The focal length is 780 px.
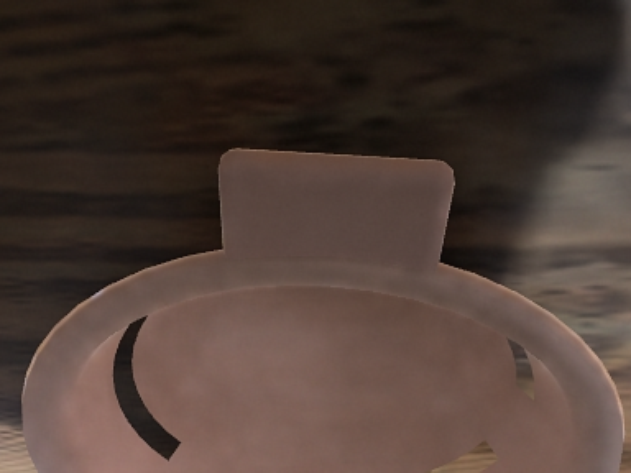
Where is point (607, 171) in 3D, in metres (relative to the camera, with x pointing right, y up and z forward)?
(0.031, 0.007, 0.082)

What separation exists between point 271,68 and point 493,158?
0.082ft

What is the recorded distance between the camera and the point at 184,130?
8.2 centimetres

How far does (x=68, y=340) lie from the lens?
0.064m

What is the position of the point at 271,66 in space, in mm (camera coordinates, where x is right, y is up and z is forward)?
(-4, 17, 76)

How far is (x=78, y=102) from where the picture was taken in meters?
0.081

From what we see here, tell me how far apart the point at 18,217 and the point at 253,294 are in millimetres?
31

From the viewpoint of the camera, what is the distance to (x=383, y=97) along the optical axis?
0.078 meters

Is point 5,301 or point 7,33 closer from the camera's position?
point 7,33

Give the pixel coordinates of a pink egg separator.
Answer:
[355,271]

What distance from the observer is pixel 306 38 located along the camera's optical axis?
74 mm

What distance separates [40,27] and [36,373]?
3.3cm

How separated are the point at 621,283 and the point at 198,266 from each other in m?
0.056

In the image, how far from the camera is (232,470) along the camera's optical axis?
3.72 inches

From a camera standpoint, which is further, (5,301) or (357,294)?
(5,301)

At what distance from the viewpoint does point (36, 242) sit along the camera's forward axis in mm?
94

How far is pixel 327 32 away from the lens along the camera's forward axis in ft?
0.242
